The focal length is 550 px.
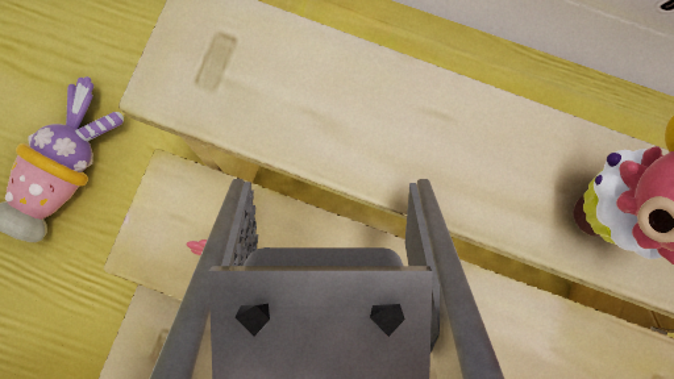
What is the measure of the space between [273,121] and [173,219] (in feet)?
0.280

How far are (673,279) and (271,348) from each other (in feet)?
0.640

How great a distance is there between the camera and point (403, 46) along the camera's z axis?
39.5 cm

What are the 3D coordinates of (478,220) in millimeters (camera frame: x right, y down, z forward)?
(54, 12, 208)

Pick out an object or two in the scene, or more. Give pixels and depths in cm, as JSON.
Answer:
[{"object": "purple pink figurine", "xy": [65, 159], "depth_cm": 33.9}]

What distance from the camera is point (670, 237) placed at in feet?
0.490

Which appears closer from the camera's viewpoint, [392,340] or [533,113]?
[392,340]

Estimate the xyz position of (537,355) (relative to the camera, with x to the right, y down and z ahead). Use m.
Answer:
(0.095, 0.079, 0.260)

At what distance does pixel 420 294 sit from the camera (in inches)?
2.62

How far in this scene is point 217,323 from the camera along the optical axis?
0.067 meters

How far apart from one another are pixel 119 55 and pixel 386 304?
371 mm

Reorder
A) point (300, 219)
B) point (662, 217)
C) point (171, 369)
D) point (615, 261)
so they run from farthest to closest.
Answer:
point (300, 219)
point (615, 261)
point (662, 217)
point (171, 369)

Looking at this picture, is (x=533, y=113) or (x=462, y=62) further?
(x=462, y=62)

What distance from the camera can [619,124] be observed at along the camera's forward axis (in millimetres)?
392

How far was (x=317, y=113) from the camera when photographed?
21.2 cm

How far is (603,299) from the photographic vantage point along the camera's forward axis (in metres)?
0.326

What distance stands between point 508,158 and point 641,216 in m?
0.064

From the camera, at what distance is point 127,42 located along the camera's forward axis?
386mm
